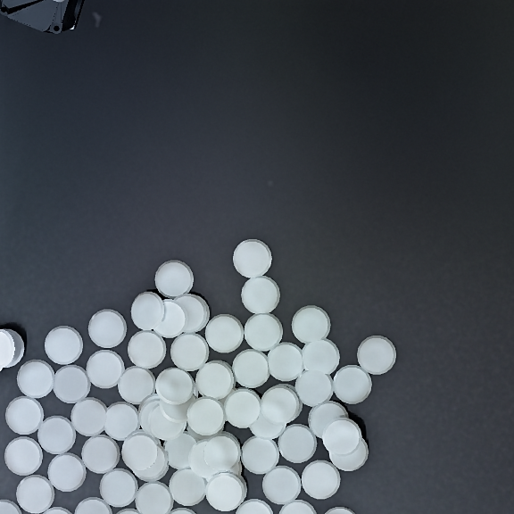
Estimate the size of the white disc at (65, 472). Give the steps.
Physical size: about 1.5 cm
Edge pixels: (53, 485), (80, 458)
Size in the image = sqrt((80 - 53)^2 + (485 - 458)^2) = 38 px
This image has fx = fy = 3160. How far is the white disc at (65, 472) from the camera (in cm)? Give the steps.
Depth = focal length * physical size / size in the image = 3160 * 1.5 / 38 = 124.7 cm
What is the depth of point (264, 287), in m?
1.282
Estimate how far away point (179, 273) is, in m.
1.285
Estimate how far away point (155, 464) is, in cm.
128.1
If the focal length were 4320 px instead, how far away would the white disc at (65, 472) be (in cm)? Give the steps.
Depth = focal length * physical size / size in the image = 4320 * 1.5 / 38 = 170.5 cm
